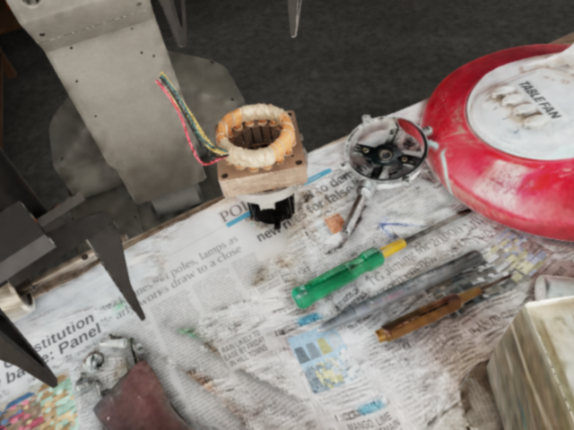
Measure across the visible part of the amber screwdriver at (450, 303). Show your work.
Real size ≈ 12.5 cm
Endpoints: (376, 337), (511, 276)
Size in the image = √((511 − 376)² + (337 − 276)²) = 148 px
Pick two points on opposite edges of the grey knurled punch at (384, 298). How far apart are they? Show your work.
Real size ≈ 15.3 cm
Endpoints: (316, 330), (481, 254)
Size in the image = √((481 − 316)² + (330 − 254)²) = 182 px
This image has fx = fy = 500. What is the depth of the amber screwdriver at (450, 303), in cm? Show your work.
Depth = focal length × real size ÷ size in the image = 500 × 12.5 ÷ 148 = 42.2 cm
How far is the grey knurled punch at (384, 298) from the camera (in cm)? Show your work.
Depth = focal length × real size ÷ size in the image = 500 × 15.3 ÷ 182 = 42.0 cm
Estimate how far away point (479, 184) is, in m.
0.441
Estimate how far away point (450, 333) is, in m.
0.390
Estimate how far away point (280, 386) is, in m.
0.381
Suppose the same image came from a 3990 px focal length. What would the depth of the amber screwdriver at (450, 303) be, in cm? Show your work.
Depth = focal length × real size ÷ size in the image = 3990 × 12.5 ÷ 148 = 337.0 cm
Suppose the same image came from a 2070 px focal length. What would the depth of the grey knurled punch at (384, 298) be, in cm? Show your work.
Depth = focal length × real size ÷ size in the image = 2070 × 15.3 ÷ 182 = 174.0 cm
